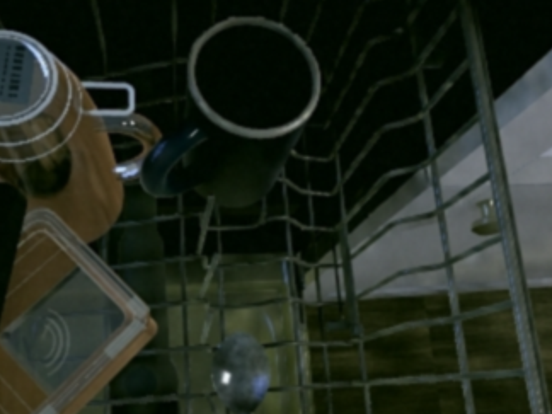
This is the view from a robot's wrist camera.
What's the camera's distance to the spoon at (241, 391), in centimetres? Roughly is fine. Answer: The spoon at (241, 391) sits about 35 centimetres away.
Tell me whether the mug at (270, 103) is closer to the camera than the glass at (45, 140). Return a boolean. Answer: false
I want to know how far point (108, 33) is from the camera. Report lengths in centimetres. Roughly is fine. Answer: That's 88 centimetres.
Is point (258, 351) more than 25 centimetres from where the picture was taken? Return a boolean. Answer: true
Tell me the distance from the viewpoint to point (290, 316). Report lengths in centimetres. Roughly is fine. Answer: Point (290, 316) sits about 70 centimetres away.
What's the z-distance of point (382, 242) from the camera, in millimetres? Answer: Somewhere near 567 millimetres.
